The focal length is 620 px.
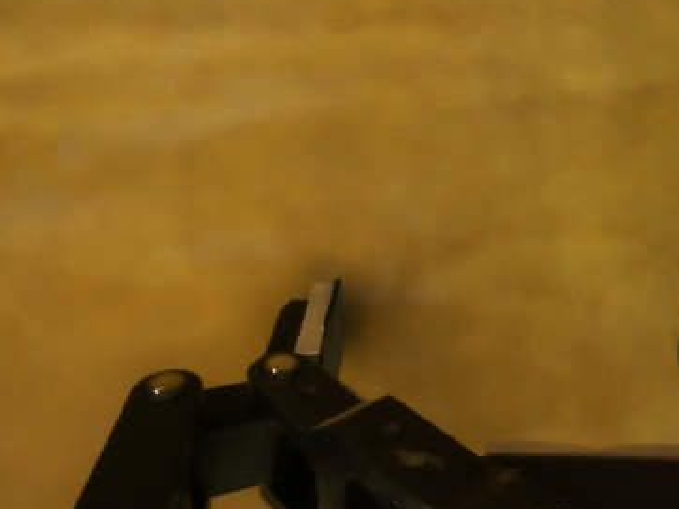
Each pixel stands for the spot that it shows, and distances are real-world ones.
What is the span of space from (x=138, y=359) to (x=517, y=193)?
0.110m

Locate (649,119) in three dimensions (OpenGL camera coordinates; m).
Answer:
(0.100, 0.043, -0.190)

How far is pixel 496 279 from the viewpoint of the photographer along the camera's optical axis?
17.7 cm

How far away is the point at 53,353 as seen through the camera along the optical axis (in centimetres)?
14.2

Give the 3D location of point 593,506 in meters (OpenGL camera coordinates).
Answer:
(0.033, -0.033, -0.080)

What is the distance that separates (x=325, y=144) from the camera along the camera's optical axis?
156mm

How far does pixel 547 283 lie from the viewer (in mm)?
183

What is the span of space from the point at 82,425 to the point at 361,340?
0.221ft

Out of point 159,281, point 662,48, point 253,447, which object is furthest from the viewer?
point 662,48

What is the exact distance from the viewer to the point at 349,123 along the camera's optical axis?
15.8cm

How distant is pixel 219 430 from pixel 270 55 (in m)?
0.088

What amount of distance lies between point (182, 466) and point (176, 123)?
81mm

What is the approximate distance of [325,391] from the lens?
0.344 feet

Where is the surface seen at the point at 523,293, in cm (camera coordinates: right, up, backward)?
(5.5, -1.1, -18.1)

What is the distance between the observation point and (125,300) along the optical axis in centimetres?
14.6

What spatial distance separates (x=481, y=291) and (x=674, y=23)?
11.0 centimetres

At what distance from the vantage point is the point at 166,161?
145mm

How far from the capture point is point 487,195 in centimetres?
17.3

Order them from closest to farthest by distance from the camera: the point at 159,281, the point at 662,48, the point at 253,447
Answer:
1. the point at 253,447
2. the point at 159,281
3. the point at 662,48

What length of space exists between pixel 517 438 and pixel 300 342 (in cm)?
9.4

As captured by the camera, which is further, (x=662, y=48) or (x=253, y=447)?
(x=662, y=48)
